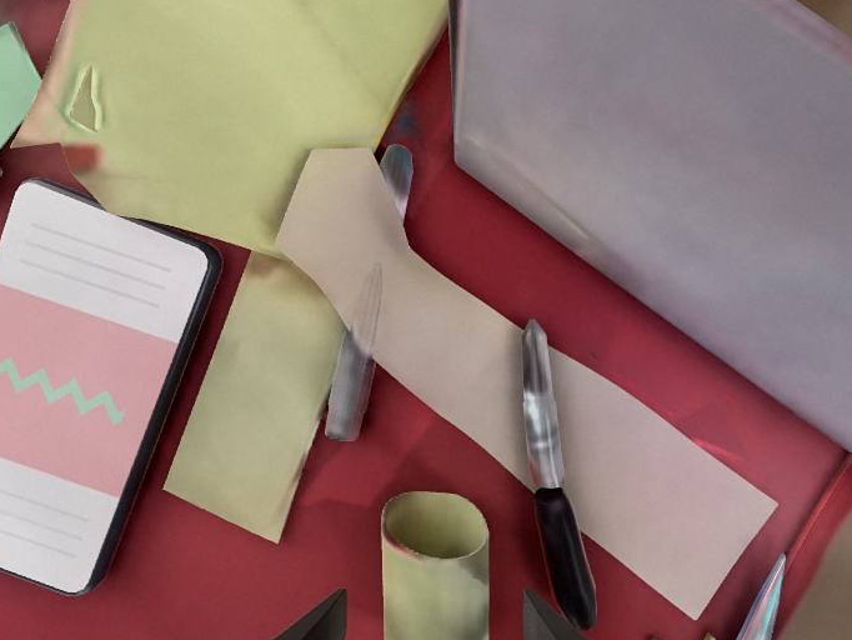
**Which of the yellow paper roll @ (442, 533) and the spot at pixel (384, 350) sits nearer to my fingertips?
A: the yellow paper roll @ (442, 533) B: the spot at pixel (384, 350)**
A

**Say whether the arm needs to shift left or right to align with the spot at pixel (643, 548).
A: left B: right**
B

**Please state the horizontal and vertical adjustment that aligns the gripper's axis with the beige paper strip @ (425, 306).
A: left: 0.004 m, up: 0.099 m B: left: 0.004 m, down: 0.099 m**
A

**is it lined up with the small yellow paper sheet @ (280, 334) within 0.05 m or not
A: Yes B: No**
B

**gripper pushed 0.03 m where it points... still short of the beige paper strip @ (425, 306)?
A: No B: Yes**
A

